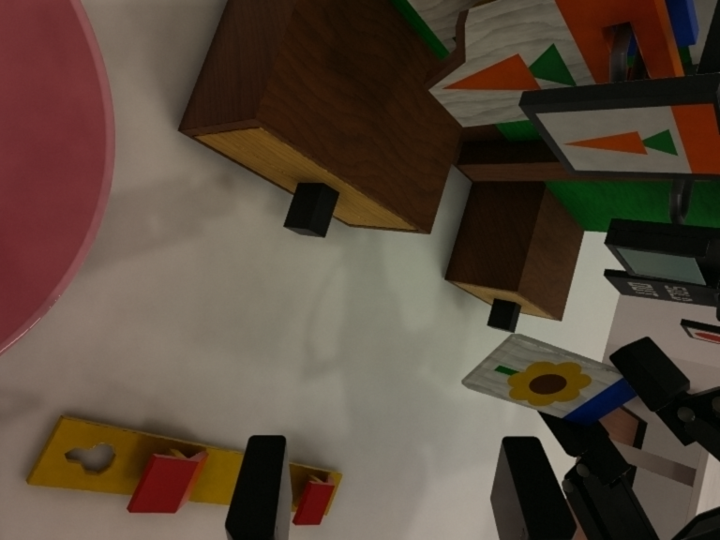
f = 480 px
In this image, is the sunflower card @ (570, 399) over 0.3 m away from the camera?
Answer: No
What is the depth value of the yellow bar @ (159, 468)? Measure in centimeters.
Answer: 20.9 cm
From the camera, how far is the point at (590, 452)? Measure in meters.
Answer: 0.167 m
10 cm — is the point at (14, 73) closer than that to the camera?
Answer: No
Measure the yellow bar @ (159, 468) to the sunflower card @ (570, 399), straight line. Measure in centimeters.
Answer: 17.1 cm
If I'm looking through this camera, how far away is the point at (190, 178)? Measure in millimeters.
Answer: 230 mm
